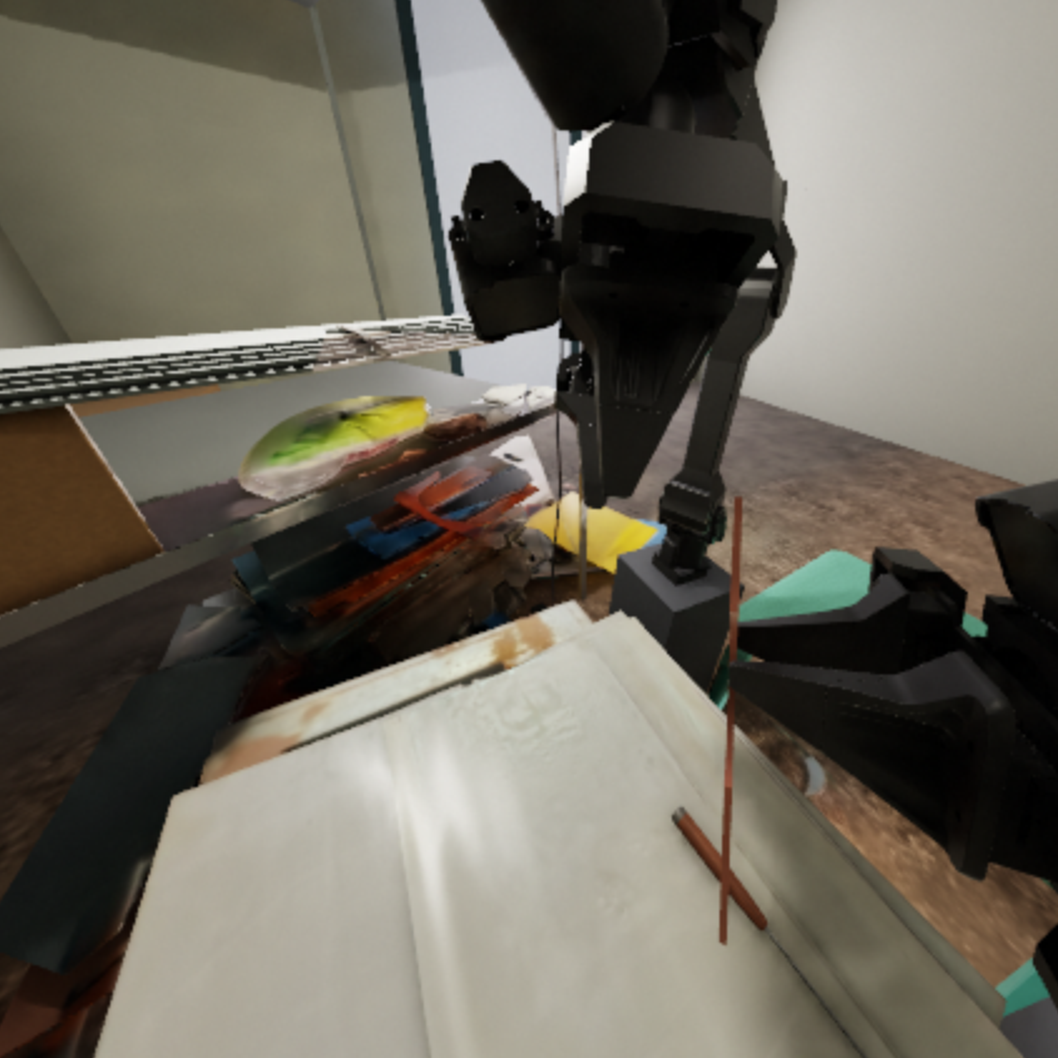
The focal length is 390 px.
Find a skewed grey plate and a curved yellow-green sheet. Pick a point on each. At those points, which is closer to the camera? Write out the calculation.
Skewed grey plate: pixel (963, 974), depth: about 23.2 cm
Curved yellow-green sheet: pixel (282, 452), depth: about 43.5 cm
Depths: 23.2 < 43.5
Closer to the camera: skewed grey plate
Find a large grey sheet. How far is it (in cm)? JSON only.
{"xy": [249, 951], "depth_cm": 21.7}
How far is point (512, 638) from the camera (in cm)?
46.8
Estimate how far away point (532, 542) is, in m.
1.02
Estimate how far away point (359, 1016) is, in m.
0.20
